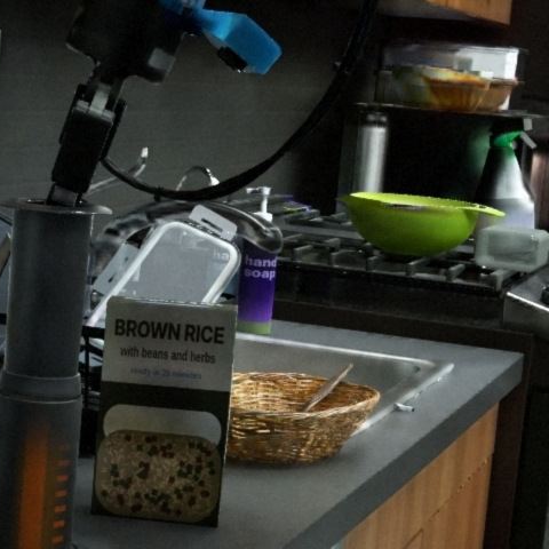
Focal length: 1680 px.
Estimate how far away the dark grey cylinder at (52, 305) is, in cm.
118.1
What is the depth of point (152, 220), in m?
2.054
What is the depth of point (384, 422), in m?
1.800
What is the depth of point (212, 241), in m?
1.788
